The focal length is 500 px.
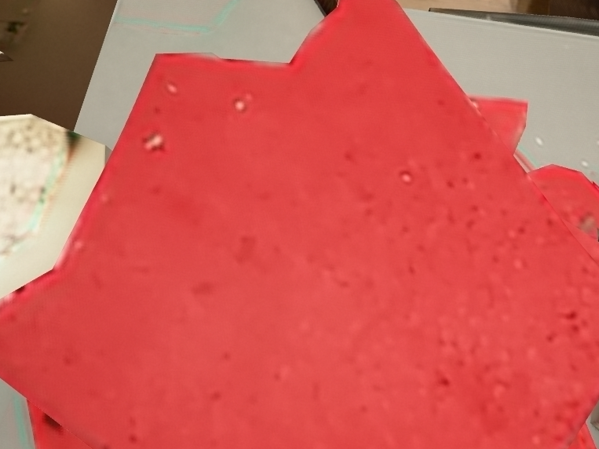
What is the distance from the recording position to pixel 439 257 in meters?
0.195

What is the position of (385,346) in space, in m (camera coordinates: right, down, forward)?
(0.031, 0.044, 0.182)

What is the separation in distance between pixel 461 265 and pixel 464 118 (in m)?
0.065

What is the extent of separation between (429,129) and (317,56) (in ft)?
0.195

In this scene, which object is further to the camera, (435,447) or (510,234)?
(510,234)

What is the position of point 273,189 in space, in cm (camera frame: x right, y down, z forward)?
(-1.1, -1.4, 20.3)

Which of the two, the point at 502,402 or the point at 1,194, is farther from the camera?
the point at 1,194

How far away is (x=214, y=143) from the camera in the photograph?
210 mm

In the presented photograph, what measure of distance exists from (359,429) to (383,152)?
0.108 m

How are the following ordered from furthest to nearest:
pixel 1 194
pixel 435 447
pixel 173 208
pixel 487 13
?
pixel 487 13 > pixel 1 194 > pixel 173 208 > pixel 435 447

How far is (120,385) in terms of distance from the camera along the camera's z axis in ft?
0.568

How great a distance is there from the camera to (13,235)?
0.219m

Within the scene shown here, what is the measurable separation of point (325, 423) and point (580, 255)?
0.377ft

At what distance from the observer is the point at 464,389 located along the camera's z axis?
0.178 meters

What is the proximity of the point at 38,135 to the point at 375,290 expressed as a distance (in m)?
0.175

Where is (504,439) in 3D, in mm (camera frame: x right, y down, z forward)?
(69, 73, 173)

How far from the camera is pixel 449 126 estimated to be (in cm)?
21.5

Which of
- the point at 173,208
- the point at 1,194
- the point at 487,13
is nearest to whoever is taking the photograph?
the point at 173,208

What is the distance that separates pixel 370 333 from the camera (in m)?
0.183

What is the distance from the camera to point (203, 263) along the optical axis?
0.190 m

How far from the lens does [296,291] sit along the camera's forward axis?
18.8 cm

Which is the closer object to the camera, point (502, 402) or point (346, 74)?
point (502, 402)

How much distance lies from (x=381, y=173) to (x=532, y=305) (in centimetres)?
7.4
